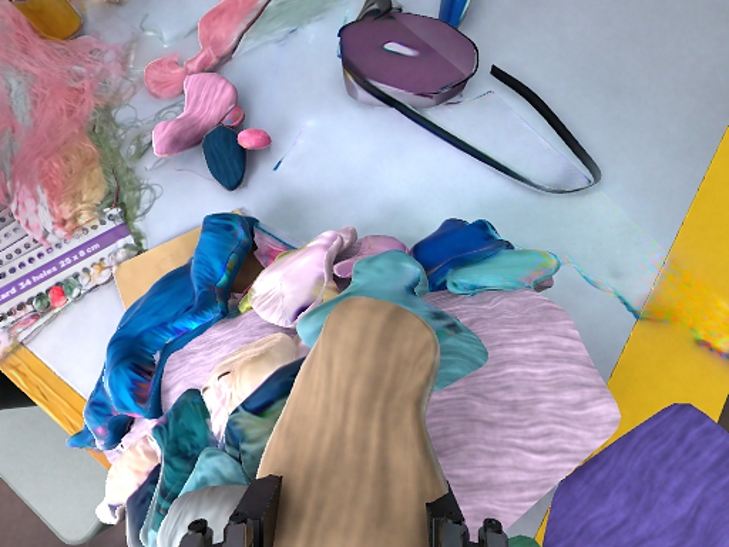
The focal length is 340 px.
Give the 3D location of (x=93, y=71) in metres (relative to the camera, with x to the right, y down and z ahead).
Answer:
(-0.502, -0.373, 0.624)

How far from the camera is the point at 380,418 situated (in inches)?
5.76

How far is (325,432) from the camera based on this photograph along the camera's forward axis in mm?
158

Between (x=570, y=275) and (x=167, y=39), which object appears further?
(x=167, y=39)

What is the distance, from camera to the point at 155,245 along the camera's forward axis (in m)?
0.522

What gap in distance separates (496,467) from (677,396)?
1.275ft

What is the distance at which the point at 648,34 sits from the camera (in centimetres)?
58.3

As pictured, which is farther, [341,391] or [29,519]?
[29,519]

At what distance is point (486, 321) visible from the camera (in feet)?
0.848

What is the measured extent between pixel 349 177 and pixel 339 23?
0.325 meters

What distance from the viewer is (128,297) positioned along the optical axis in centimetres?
48.1

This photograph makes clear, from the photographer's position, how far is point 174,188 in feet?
1.798

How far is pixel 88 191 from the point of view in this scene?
522 millimetres

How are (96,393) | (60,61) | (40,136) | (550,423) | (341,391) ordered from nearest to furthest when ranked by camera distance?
(341,391)
(550,423)
(96,393)
(40,136)
(60,61)

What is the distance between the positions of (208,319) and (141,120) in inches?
17.51

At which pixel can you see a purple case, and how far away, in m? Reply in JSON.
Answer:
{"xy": [390, 51], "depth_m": 0.528}

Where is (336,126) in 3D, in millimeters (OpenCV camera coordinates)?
(-47, -247, 565)

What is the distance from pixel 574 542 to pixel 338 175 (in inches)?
19.68
